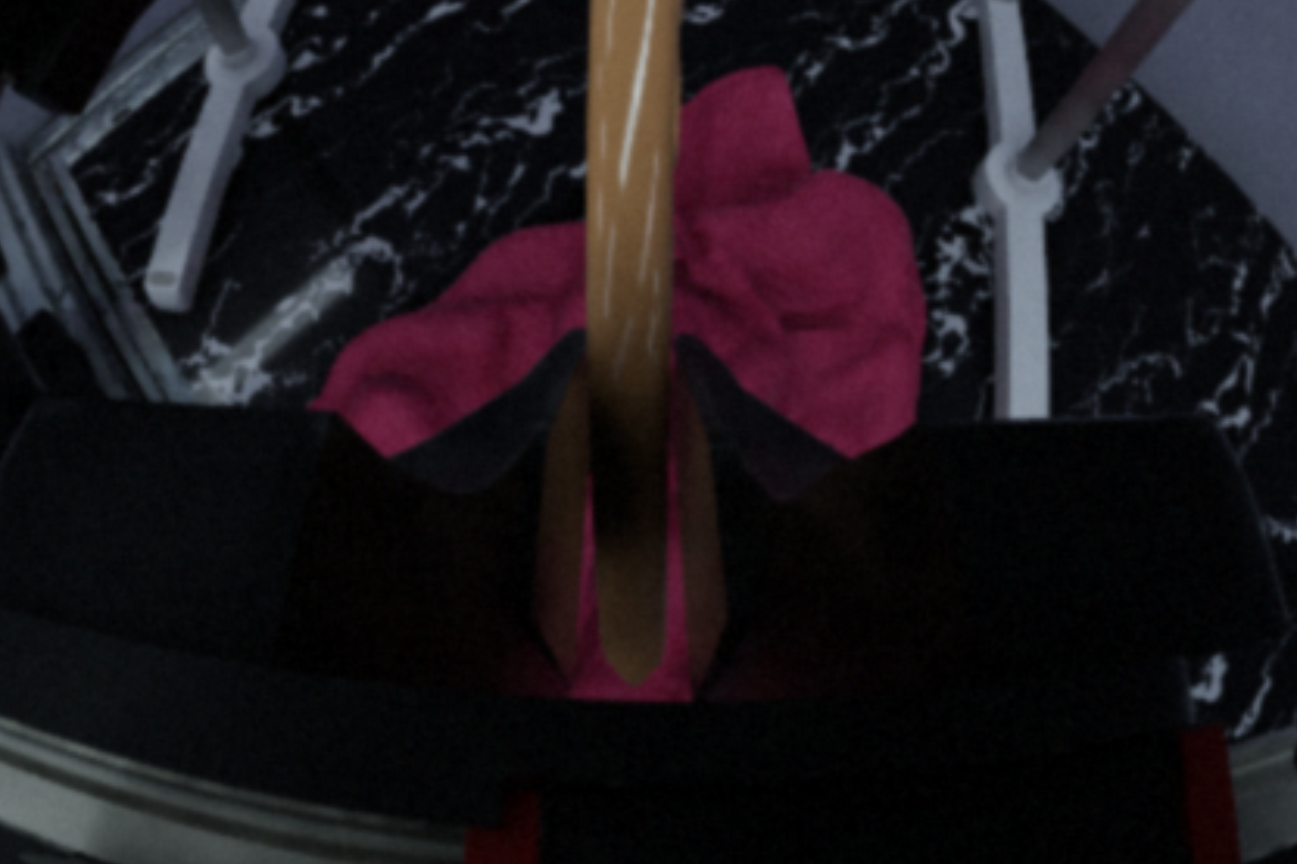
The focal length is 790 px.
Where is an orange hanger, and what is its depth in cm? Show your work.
Location: (650, 98)
Opposite edges: (586, 128), (679, 131)
Apparent size = √((679 − 586)² + (131 − 128)²) = 93 px
True size ≈ 1.4 cm
Depth = focal length × true size / apparent size = 790 × 1.4 / 93 = 11.9 cm
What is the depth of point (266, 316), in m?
0.459
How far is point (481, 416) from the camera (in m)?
0.094
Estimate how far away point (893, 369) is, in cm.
45.3
